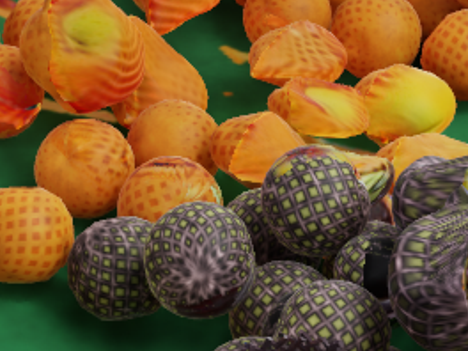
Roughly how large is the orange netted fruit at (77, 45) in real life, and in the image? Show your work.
True size ≈ 8.8 cm
Edge pixels: (40, 8), (129, 97)
Apparent size = √((129 − 40)² + (97 − 8)²) = 126 px
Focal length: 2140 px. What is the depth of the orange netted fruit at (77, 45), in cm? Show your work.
Depth = focal length × true size ÷ apparent size = 2140 × 8.8 ÷ 126 = 149.5 cm
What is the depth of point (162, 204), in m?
1.418
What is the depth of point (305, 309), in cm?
124.4
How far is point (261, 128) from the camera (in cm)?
146.1
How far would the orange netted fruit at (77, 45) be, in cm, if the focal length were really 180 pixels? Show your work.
Depth = focal length × true size ÷ apparent size = 180 × 8.8 ÷ 126 = 12.6 cm
